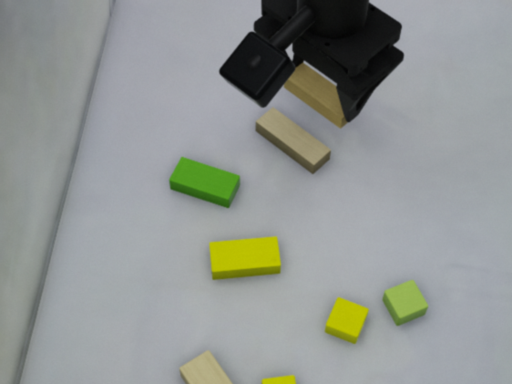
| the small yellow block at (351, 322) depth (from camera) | 27 inches |
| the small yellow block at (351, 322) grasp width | 1 inch |
